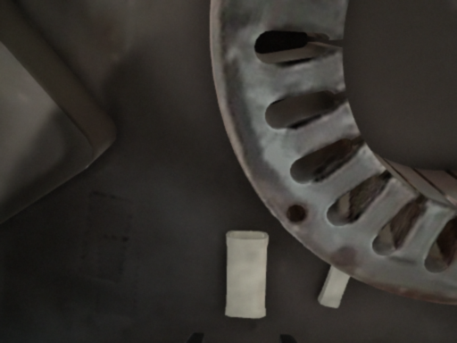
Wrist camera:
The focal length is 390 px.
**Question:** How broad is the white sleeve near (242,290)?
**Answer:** 0.012 m

